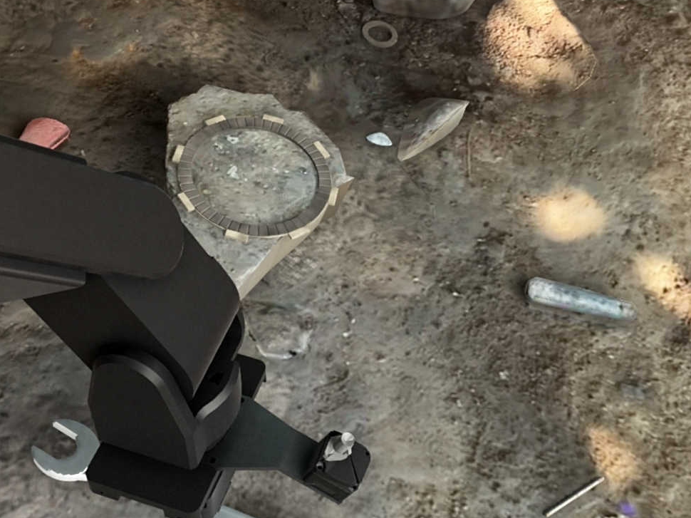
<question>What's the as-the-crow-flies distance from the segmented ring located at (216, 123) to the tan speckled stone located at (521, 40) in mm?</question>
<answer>about 335 mm</answer>
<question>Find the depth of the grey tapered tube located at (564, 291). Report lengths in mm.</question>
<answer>about 823 mm</answer>
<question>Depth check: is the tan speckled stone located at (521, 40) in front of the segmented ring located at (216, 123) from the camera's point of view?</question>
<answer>nope</answer>
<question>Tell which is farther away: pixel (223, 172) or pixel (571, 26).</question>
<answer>pixel (571, 26)</answer>
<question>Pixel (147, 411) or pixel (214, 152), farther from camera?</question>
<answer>pixel (214, 152)</answer>
